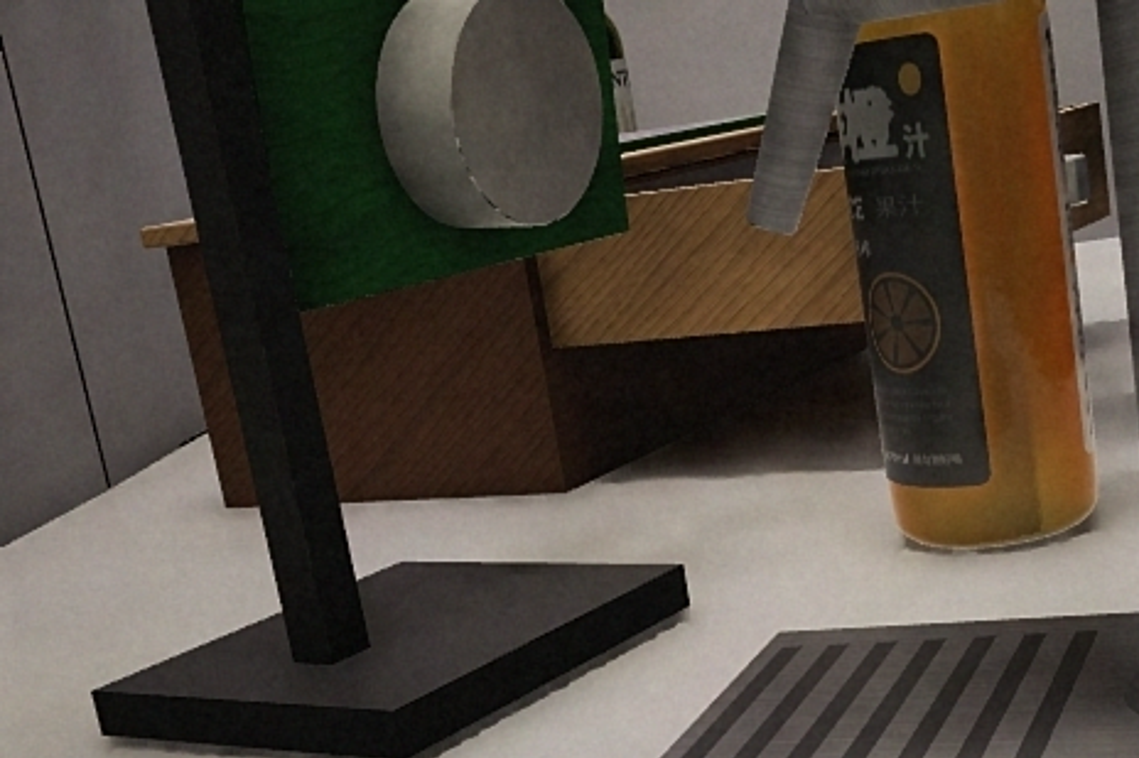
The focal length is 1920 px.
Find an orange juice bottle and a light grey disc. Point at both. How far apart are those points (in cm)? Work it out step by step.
Orange juice bottle: pixel (983, 405), depth ~ 45.4 cm
Light grey disc: pixel (457, 96), depth ~ 41.7 cm
Gap in the image plane ~ 13.4 cm
Depth gap = 45.4 - 41.7 = 3.7 cm
Straight-line distance = sqrt(gap in the image plane**2 + depth gap**2) = sqrt(13.4**2 + 3.7**2) = 13.9 cm
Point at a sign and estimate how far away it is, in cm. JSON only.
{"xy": [241, 131], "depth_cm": 38.5}
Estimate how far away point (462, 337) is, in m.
0.613
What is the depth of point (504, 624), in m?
0.420
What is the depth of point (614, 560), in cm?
51.7
